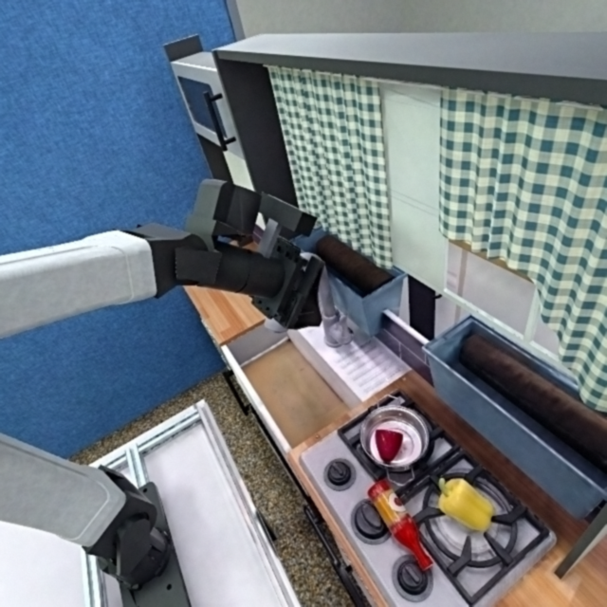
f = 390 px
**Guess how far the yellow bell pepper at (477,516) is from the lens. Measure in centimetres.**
47.2 cm.

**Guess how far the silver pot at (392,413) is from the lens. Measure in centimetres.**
60.9 cm.

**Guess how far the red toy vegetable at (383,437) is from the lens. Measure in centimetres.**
55.8 cm.

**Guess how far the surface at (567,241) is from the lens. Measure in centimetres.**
32.2 cm.

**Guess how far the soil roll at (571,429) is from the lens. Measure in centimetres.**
44.5 cm.

